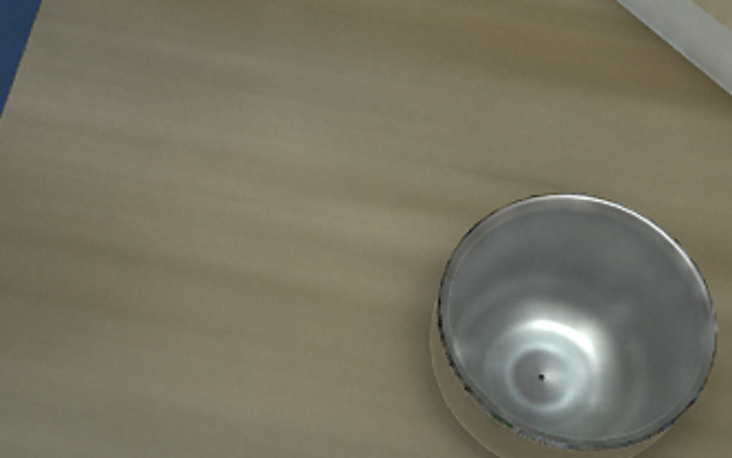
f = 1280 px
Depth estimate for point <608, 426>, please.
A. 40.2 cm B. 101.2 cm C. 63.8 cm
A
Guess how far point <590, 432> is from the lens.
A. 40.2 cm B. 73.6 cm
A
What's the distance to the small bowl at <527, 367> from the camera position?
A. 20.8 cm B. 41.5 cm
B
Tell me how far into the scene point <568, 204> sits, measured from the camera.
A. 68.5 cm B. 121.5 cm C. 215.6 cm D. 38.6 cm
D
From where this photo was taken, how far away is point <489, 272>?
A. 19.2 cm B. 41.0 cm
B
